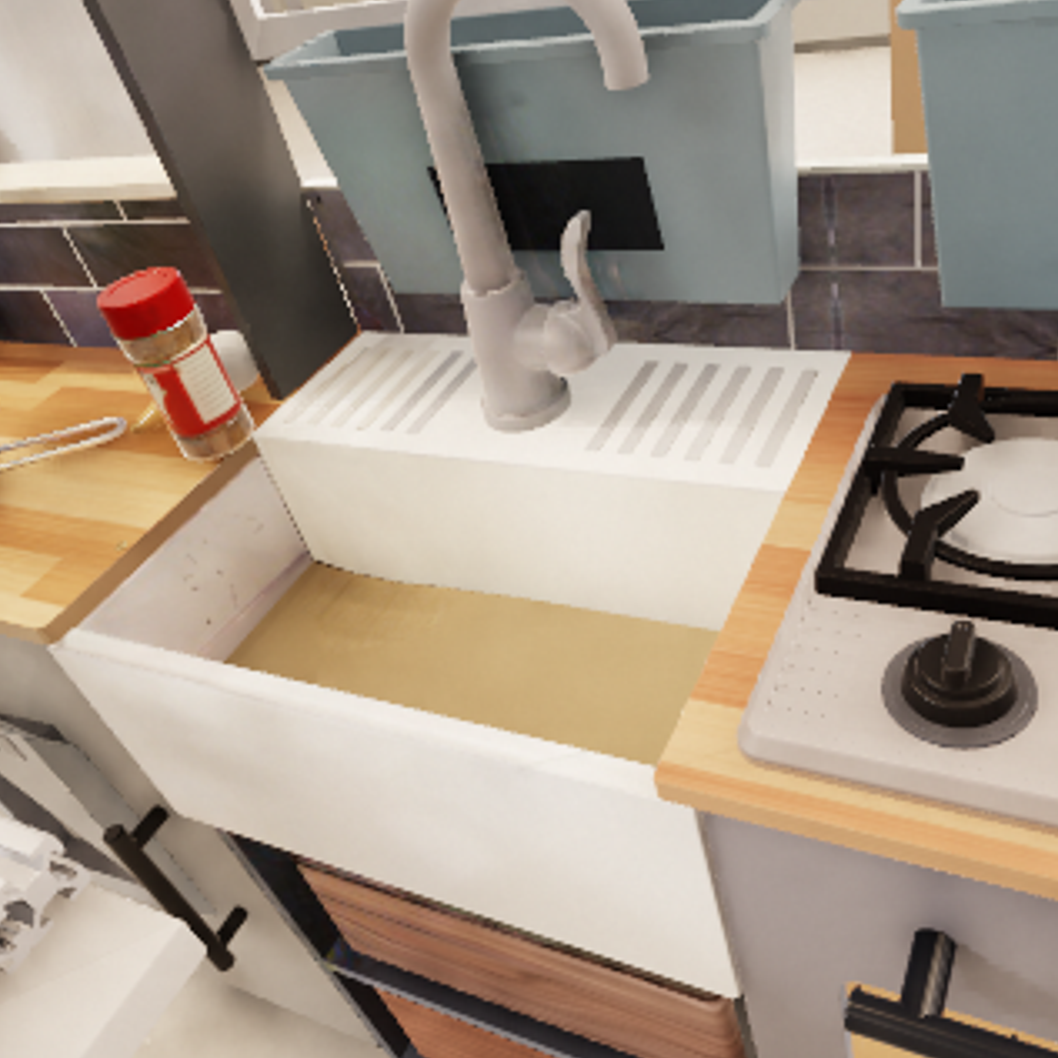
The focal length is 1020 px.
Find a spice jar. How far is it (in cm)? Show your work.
Position in the image: (181, 368)
Edges: (160, 330), (221, 456)
Apparent span = √((221 - 160)² + (456 - 330)²) = 140 px
Actual span ≈ 7.9 cm
Depth = focal length × actual span / apparent span = 1020 × 7.9 / 140 = 57.6 cm
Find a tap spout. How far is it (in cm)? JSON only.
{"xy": [428, 61], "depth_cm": 43.5}
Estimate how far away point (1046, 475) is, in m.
0.398
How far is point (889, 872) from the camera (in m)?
0.337
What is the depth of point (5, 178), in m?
0.627
